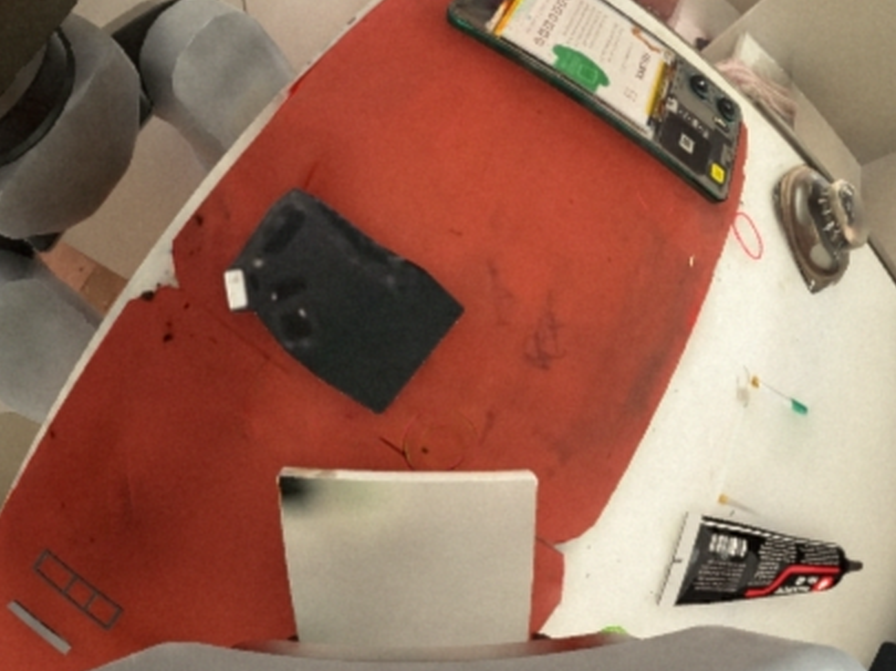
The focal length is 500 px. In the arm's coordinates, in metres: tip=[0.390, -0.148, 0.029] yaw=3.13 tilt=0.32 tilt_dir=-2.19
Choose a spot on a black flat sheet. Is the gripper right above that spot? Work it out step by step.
Black flat sheet: at (350, 319)
Where the gripper would land: (389, 584)
Offset right in the image ≈ -0.013 m
Offset up in the image ≈ 0.097 m
Image right, in the arm's axes = (cos(yaw), sin(yaw)) = (cos(3.13), sin(3.13)) = (-1.000, 0.012)
Image up, in the arm's axes = (-sin(yaw), cos(yaw)) = (-0.012, -1.000)
Move = offset right × image right + offset up × image up = -0.013 × (-1.000, 0.012) + 0.097 × (-0.012, -1.000) = (0.012, -0.097) m
Goal = tip + move = (0.390, -0.148) + (0.012, -0.097) = (0.402, -0.245) m
Distance to move = √(0.012² + (-0.097)²) = 0.098 m
Lined up (within 0.02 m)? 0.098 ≥ 0.02, so no
